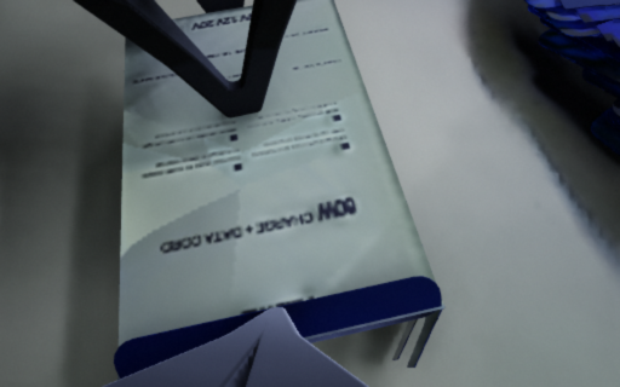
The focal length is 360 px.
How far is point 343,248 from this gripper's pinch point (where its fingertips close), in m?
0.033

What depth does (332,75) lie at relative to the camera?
15.3cm

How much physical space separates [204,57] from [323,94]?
0.049m

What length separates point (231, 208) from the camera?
5.02 inches

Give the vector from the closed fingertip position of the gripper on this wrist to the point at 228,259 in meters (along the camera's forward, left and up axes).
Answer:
(0.014, 0.018, 0.017)

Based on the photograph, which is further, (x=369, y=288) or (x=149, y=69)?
(x=149, y=69)

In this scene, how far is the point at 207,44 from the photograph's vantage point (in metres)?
0.163

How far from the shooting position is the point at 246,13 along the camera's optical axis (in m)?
0.171

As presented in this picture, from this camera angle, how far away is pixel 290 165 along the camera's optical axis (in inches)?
5.29

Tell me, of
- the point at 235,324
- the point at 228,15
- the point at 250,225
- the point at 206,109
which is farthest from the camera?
the point at 228,15

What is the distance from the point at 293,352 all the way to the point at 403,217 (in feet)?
0.250

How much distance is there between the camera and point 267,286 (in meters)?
0.115

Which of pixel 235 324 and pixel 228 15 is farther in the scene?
pixel 228 15

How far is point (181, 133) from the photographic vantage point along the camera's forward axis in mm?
142

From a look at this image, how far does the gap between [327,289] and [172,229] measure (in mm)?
57

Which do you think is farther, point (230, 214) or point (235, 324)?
point (230, 214)

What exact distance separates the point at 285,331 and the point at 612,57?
7.37 inches

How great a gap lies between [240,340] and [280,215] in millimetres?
62

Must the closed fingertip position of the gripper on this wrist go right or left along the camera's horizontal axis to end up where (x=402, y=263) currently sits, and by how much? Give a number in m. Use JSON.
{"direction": "right", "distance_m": 0.039}

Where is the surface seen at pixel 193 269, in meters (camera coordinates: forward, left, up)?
(0.119, 0.038, -0.025)

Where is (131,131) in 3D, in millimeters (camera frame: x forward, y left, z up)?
(144, 71, 25)

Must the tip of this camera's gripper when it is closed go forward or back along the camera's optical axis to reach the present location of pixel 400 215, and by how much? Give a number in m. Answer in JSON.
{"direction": "forward", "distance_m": 0.019}

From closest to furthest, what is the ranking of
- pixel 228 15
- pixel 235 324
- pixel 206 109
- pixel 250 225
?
1. pixel 235 324
2. pixel 250 225
3. pixel 206 109
4. pixel 228 15

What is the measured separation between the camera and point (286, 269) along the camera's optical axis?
11.7 centimetres

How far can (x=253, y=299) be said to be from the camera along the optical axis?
11.4 cm

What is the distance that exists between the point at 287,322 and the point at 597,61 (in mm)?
185

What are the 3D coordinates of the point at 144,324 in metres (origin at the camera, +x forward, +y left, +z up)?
(0.111, 0.051, -0.040)
